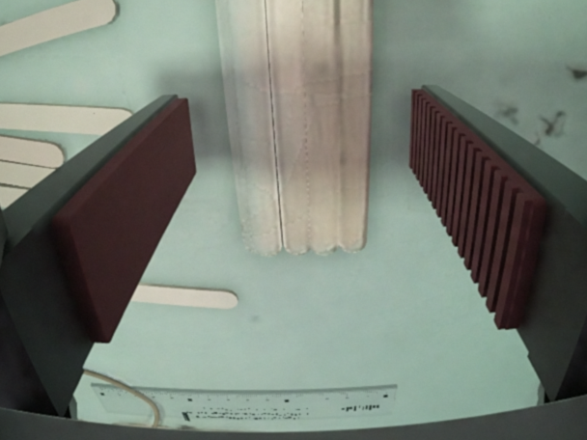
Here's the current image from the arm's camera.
I need to know if the clear plastic ruler at (190, 405) is closer than 0.11 m to the camera. True or false?
false
Depth reading at the surface at (496, 164)?
0.066 m
I wonder if the surface at (422, 104) is further away from the camera than the surface at (36, 108). True or false?
false
depth from camera for the surface at (186, 146)
0.116 m
Does the camera see the surface at (426, 121) from a shorter distance than the surface at (356, 65)? True or false?
true
Where along the depth axis is the surface at (101, 13), counting from the camera?
0.123 m
need distance the surface at (101, 13) to the clear plastic ruler at (190, 405)
0.193 m
